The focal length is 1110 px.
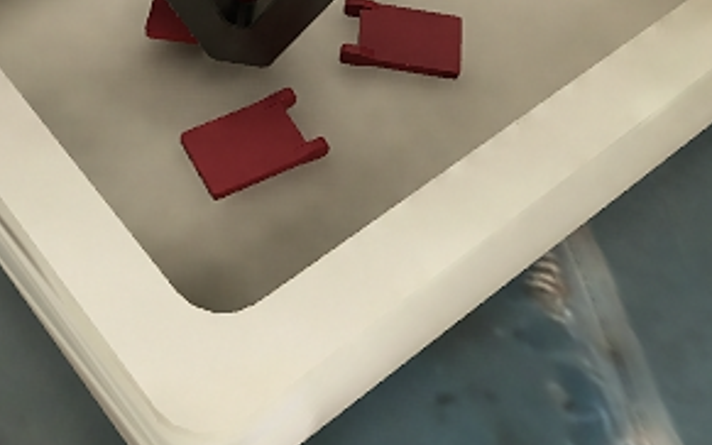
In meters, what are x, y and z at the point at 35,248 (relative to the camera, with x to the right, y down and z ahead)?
(-0.046, 0.004, 0.158)

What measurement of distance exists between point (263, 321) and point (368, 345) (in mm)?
22

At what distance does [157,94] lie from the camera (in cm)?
23.9

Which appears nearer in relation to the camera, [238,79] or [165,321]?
[165,321]

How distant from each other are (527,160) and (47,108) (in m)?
0.109

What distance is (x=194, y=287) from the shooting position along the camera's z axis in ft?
0.711

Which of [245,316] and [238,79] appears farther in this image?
[238,79]

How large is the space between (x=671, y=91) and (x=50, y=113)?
12.4cm

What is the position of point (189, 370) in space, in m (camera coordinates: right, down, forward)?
(-0.023, 0.020, 0.151)

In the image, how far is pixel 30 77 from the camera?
9.28 inches

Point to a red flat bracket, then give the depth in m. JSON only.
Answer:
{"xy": [395, 25], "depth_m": 0.254}

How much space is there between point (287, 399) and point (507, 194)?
0.046 meters

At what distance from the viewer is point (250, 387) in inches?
5.93

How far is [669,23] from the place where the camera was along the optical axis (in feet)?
0.643

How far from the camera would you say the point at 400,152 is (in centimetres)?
24.0

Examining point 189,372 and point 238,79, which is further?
point 238,79

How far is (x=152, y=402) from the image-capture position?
14.7 cm

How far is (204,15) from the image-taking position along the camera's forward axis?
0.707ft
